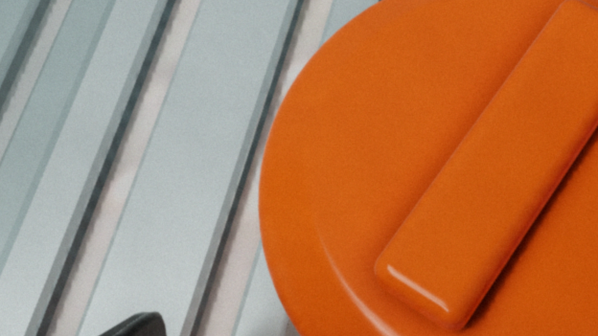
fingertips to the spot at pixel x=144, y=42 along approach axis ... 7.9 centimeters
jaw tip to the spot at pixel x=29, y=218 distance ... 9.5 centimeters
hand lateral shift for the spot at pixel x=144, y=42 ... Left 6.4 centimeters
